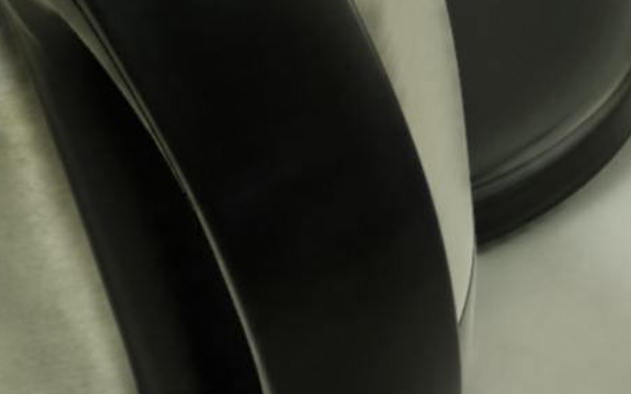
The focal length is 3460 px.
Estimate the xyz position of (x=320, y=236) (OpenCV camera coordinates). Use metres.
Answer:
(0.001, 0.006, 0.486)

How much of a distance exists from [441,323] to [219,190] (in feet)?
0.143

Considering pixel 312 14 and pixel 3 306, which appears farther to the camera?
pixel 3 306

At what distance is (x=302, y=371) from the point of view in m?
0.496

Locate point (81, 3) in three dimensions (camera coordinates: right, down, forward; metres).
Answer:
(-0.033, -0.027, 0.488)

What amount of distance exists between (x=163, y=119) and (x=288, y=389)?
0.045 metres

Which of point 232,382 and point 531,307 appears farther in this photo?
point 531,307

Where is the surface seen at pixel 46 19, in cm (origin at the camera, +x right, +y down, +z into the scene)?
(-4.1, -2.7, 52.6)

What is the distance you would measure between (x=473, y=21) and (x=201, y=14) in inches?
10.94

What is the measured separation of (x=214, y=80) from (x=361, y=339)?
0.044 m

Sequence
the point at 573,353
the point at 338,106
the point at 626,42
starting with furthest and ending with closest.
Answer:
the point at 626,42
the point at 573,353
the point at 338,106

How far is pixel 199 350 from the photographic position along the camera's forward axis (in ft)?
1.882

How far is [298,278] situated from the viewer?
48.7cm

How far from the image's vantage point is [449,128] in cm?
62.6

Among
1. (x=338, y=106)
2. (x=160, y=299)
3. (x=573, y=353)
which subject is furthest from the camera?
(x=573, y=353)

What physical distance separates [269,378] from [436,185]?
13.1 cm

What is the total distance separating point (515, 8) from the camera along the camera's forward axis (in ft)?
2.493

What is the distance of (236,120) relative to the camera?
0.482 meters

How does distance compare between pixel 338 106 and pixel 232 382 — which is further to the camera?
pixel 232 382

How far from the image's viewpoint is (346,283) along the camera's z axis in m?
0.490

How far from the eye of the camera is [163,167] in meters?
0.550

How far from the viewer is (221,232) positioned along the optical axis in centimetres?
48.3

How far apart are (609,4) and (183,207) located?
22.5cm
